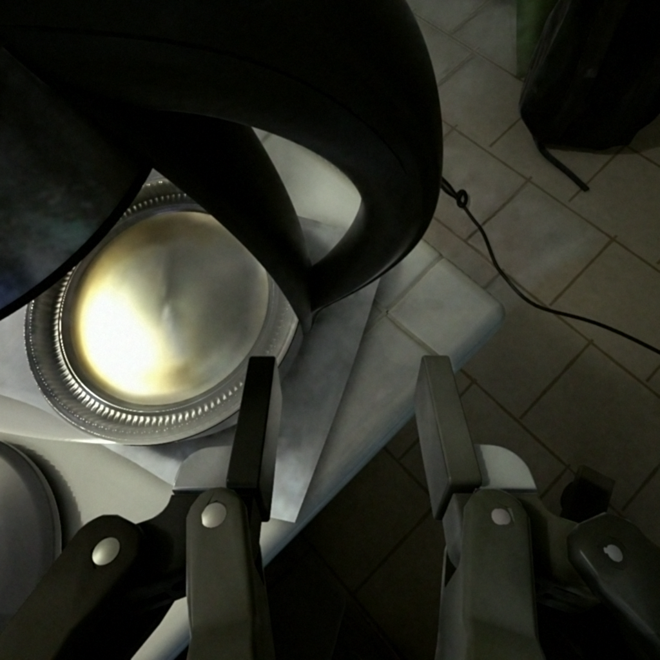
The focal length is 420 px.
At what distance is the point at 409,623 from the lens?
1.000m

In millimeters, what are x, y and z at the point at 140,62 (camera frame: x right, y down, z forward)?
(-33, -47, 73)

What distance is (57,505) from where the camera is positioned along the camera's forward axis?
9.60 inches

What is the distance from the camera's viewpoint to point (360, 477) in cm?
111.0

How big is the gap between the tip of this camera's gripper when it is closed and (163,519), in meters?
0.059

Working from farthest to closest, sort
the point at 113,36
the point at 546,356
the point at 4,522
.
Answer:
the point at 546,356 > the point at 4,522 > the point at 113,36

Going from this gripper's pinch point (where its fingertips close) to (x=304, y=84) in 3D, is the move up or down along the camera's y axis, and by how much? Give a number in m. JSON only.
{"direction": "up", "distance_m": 0.059}

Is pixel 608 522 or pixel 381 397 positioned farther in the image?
pixel 381 397

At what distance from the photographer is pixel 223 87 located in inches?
3.11

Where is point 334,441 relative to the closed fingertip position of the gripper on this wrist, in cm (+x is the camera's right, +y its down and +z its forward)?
(-0.3, 5.0, 11.3)

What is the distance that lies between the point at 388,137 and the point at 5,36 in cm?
7.2

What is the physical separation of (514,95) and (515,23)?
1.078 ft

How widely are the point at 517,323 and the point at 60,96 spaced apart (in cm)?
125.6

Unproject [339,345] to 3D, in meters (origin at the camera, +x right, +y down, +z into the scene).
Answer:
(0.006, 0.009, 0.249)

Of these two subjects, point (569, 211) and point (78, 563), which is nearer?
point (78, 563)

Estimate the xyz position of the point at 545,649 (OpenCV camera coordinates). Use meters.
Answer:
(0.398, 0.590, 0.774)

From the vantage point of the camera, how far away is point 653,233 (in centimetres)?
122.9

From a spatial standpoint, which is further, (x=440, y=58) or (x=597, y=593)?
(x=440, y=58)

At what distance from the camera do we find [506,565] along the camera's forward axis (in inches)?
2.86

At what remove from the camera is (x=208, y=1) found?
0.067m

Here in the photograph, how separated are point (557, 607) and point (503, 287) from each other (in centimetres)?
124.5

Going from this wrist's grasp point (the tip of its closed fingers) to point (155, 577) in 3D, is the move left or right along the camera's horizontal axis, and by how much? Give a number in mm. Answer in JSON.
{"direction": "left", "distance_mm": 38}

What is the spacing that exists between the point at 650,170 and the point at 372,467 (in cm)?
123.7

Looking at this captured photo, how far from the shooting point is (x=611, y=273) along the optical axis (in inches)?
47.48

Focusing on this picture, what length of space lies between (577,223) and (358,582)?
1184 millimetres

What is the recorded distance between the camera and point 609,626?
84 mm

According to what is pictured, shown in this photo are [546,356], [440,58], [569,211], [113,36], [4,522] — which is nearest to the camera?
[113,36]
